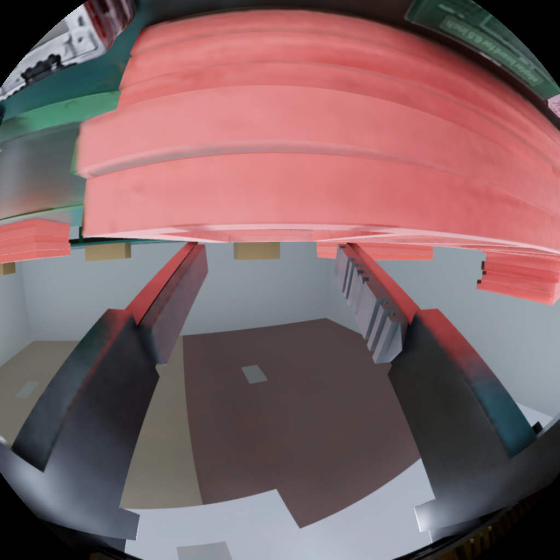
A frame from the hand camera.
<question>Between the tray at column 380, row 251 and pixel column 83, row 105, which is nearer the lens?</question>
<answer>Pixel column 83, row 105.</answer>
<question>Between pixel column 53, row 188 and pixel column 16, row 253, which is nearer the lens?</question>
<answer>Pixel column 53, row 188.</answer>
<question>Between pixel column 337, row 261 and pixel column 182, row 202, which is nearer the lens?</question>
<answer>Pixel column 182, row 202.</answer>
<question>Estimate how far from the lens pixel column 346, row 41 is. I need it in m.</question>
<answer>0.053 m.</answer>
